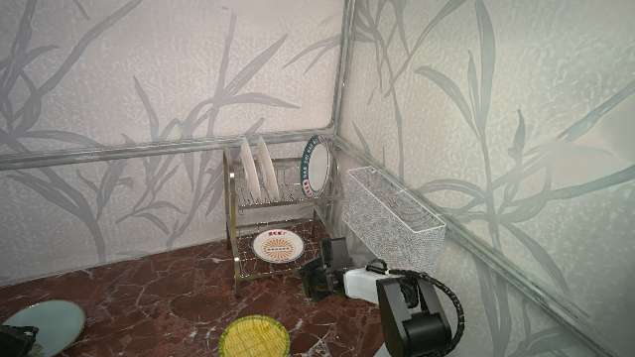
From the look of it, the mesh basket at (380, 257) is 1.043 meters from the camera.
The straight-line distance between the white plate at (312, 160) and the mesh basket at (380, 257) is 0.372 meters.
The distance from the camera to the white plate at (312, 160) comes out to 1.195 meters.
